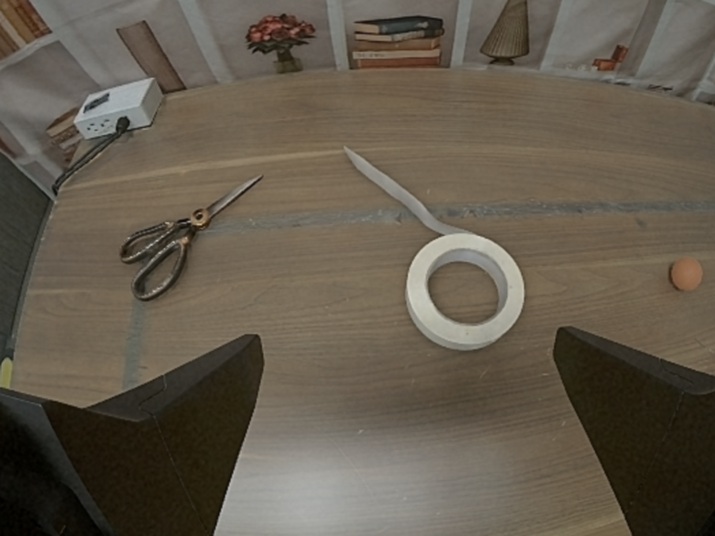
**Along the viewing direction, how far away is the masking tape seen at (430, 258), in mm?**
Close to 379 mm.

**Depth of pixel (119, 187) from the viewer, in mm?**
Estimated at 477 mm.

**Camera distance of the scissors seen at (172, 229), in mm?**
Somewhere near 425 mm.

**If you stretched a string from the white power strip box seen at (111, 119) straight to the masking tape seen at (430, 258), how long would it be, in mm?**
The distance is about 516 mm.

**Pixel (227, 56) is how far from the camera, in mm?**
Around 500 mm.

**Find the distance between the white power strip box seen at (111, 119) and the camera. [mm]**
It's 496 mm away.

